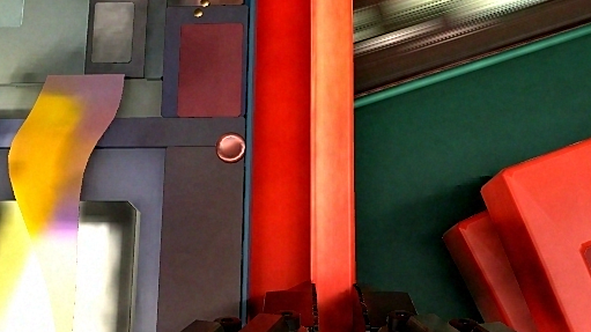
Could you work out the distance between the red tray at (472, 249) and point (526, 287)? 2.0 centimetres
Which has the larger distance to the camera, point (526, 287) or point (444, 216)? point (444, 216)
I'd like to know the distance between point (359, 297) and point (495, 280). 6.0 centimetres
Looking at this photo, is point (512, 297) or point (359, 297) farther from where the picture was taken? point (512, 297)
What's the camera depth reading for the red tray at (472, 249)? 24.4 centimetres
what depth is point (334, 29) at 24.2 centimetres
